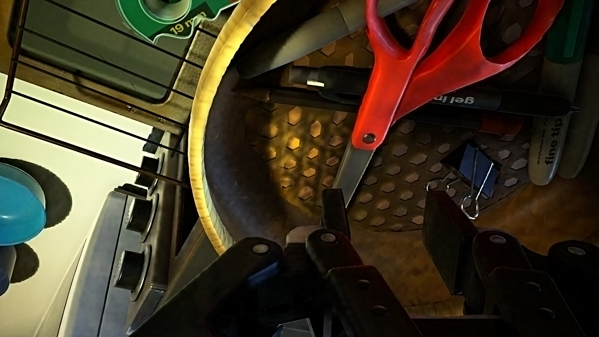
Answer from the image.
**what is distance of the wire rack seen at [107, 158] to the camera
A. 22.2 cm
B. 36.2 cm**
B.

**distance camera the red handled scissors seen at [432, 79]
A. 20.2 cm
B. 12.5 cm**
A.

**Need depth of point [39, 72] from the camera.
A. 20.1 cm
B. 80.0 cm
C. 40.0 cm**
C.

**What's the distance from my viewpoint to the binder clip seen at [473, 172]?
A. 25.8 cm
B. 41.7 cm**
A.

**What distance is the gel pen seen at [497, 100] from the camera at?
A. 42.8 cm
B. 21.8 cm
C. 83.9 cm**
B.

